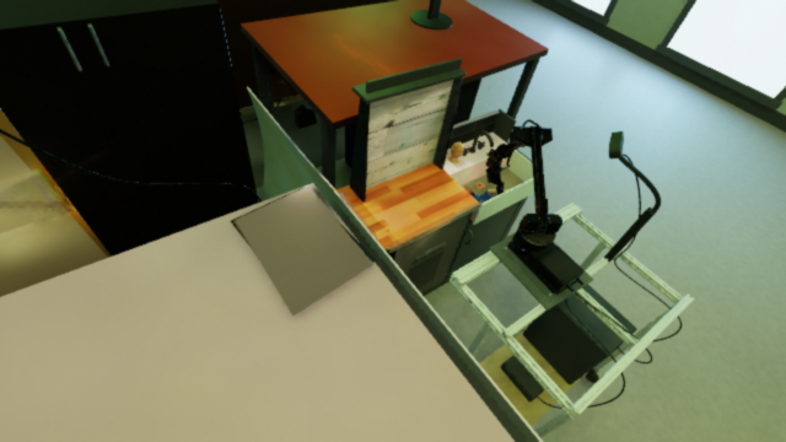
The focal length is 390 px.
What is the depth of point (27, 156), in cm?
104.0
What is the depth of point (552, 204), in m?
2.18
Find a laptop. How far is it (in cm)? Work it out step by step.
Position in the image: (303, 231)
Opposite edges: (264, 267), (336, 219)
Size in pixels = √((336 − 264)² + (267 − 219)²) = 87 px
Actual size ≈ 20.9 cm
Depth = focal length × actual size / size in pixels = 390 × 20.9 / 87 = 93.7 cm
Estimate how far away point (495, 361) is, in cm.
135.9
